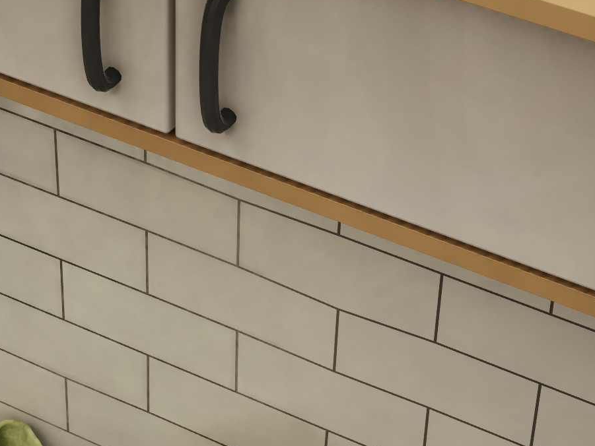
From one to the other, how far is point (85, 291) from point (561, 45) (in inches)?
14.11

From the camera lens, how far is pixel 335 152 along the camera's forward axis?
0.74 meters

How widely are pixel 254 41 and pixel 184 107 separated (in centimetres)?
5.1

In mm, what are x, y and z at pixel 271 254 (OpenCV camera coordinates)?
(-12, 14, 877)

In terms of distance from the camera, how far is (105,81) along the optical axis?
0.77m

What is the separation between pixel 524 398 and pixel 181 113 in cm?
19.7

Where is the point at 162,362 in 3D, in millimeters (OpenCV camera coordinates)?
(-65, 67, 953)

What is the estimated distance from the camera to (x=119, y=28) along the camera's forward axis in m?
0.77

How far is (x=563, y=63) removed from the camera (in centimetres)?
66.9

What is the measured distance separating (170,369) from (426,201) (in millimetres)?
259

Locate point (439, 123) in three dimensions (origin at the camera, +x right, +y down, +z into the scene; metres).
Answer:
(0.051, -0.036, 0.709)

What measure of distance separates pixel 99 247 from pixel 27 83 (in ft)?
0.46

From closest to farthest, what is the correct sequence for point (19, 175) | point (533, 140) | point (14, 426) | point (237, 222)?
point (533, 140)
point (237, 222)
point (19, 175)
point (14, 426)

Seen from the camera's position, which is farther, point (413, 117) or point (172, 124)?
point (172, 124)

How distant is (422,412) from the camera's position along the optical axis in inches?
34.61

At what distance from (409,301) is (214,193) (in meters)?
0.10

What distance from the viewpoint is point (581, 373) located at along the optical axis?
0.82 m

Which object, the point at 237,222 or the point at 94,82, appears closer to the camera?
the point at 94,82

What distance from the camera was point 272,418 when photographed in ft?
3.06

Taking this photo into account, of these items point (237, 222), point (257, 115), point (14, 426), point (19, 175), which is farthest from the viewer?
point (14, 426)

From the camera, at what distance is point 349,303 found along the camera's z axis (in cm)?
86.7

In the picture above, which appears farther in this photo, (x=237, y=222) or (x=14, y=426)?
(x=14, y=426)

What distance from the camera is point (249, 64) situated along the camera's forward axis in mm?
741
